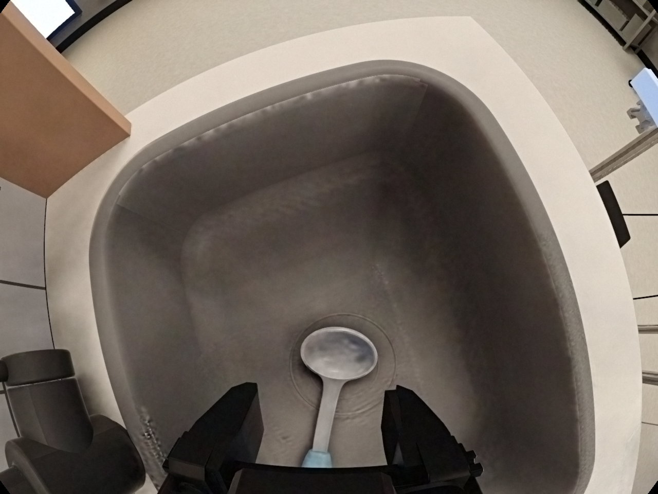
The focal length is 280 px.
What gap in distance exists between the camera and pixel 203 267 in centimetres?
15.7

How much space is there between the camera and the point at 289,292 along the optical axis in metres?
0.153

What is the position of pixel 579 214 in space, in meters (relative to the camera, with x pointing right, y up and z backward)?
(0.107, 0.014, -0.084)

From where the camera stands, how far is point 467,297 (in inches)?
5.49

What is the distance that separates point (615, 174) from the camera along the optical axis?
0.781 meters

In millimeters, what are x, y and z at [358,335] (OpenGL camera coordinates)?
(14, -42, -127)

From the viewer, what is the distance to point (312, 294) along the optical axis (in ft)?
0.498

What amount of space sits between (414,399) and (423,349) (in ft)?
0.185

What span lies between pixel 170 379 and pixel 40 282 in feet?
0.296

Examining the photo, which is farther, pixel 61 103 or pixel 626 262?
pixel 626 262

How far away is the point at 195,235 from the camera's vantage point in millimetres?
155

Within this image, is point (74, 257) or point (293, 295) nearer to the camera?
point (74, 257)

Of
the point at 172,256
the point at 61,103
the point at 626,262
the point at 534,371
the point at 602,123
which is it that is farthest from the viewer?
the point at 602,123

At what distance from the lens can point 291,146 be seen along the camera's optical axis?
0.407 ft

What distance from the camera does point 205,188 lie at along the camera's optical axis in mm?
129

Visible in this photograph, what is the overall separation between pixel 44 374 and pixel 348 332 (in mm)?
129

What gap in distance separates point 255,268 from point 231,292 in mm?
20
